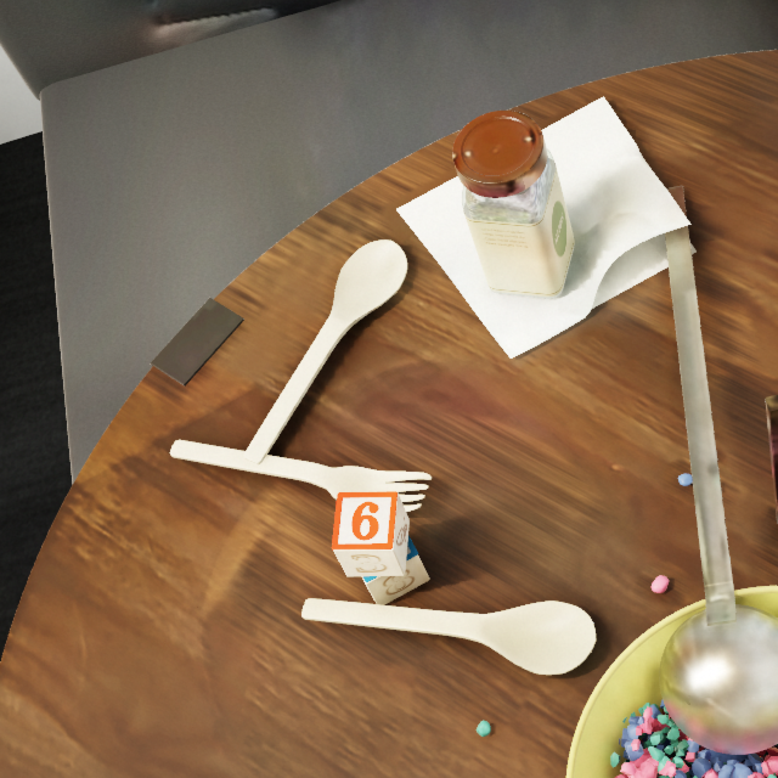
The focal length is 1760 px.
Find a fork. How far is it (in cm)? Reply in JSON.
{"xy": [328, 474], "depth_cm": 88.8}
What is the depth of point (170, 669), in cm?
86.4
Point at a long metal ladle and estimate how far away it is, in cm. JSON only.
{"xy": [702, 667], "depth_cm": 71.9}
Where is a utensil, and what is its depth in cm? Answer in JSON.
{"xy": [364, 277], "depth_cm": 95.6}
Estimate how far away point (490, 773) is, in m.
0.798
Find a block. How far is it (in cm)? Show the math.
Position in the image: (366, 524)
Edge pixels: (370, 492), (370, 575)
Apparent span = 575 - 492 = 83 px
Actual span ≈ 4.1 cm
Depth = focal length * actual span / apparent span = 1760 * 4.1 / 83 = 86.9 cm
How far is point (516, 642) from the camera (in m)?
0.825
